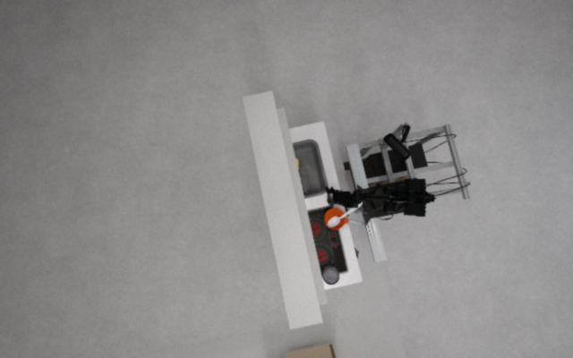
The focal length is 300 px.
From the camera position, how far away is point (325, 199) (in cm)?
126.5

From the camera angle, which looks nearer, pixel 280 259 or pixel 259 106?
pixel 280 259

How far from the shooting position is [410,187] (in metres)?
0.836

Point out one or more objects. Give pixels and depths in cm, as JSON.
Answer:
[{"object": "orange pan", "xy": [334, 213], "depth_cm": 124.6}]

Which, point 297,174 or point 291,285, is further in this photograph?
point 297,174

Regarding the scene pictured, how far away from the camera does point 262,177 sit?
84.0 cm

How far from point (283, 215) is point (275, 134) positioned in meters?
0.227

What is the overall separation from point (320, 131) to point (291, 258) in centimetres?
65.7

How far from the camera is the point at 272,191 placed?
32.86 inches

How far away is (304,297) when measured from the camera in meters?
0.798

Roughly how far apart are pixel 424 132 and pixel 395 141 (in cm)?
45.7

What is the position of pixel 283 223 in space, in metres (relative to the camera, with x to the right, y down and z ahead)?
(-0.009, 0.120, 0.823)

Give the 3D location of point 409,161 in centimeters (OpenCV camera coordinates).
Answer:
(50.1, -7.1, 123.3)

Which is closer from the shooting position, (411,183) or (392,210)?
(411,183)

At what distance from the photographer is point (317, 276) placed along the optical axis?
3.118ft

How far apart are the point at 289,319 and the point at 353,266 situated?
509 mm

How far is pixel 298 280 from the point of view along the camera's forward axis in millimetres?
804

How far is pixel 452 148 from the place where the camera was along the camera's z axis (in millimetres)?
1219
